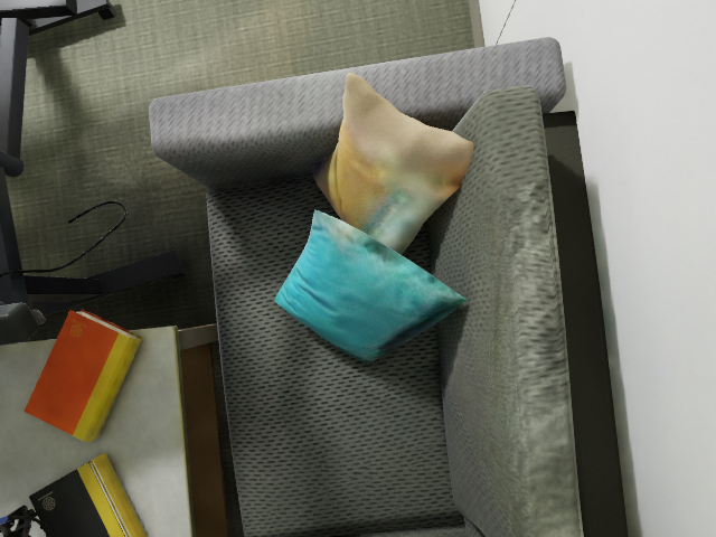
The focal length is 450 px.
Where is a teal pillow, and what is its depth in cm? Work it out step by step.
Pixel: (389, 292)
Edge pixels: (301, 255), (418, 334)
Span in the image = √((418 - 301)² + (334 - 255)²) = 141 px
Physical span ≈ 26.8 cm
Distance = focal length · physical span / span in the image = 450 · 26.8 / 141 = 85.5 cm
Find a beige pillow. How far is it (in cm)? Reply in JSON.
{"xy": [370, 165], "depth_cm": 80.0}
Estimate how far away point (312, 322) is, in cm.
90.2
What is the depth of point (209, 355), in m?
1.266
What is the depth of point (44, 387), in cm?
98.0
